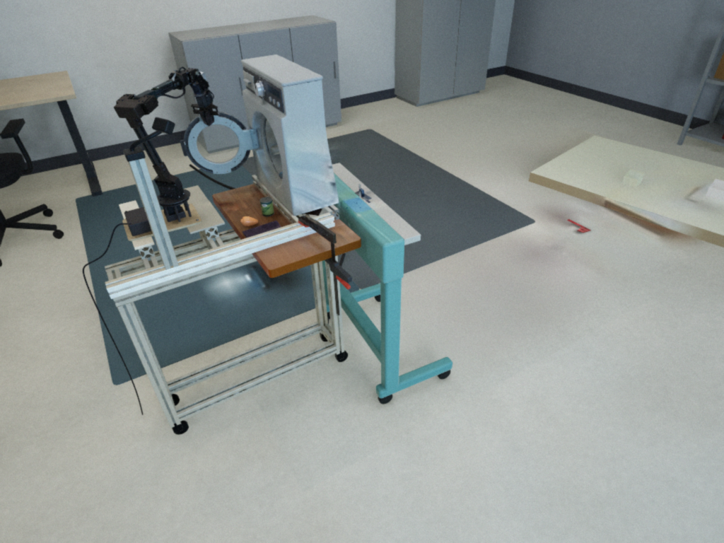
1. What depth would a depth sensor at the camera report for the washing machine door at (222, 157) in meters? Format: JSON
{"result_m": 1.73}
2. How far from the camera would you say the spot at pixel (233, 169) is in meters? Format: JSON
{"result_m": 1.78}
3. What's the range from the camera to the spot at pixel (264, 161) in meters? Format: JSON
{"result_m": 1.76}
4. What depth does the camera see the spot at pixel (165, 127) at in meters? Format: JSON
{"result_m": 1.17}
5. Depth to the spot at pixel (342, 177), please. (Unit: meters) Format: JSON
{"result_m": 1.83}
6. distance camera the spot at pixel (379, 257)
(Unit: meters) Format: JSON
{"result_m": 1.49}
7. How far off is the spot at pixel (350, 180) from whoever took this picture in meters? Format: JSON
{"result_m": 1.80}
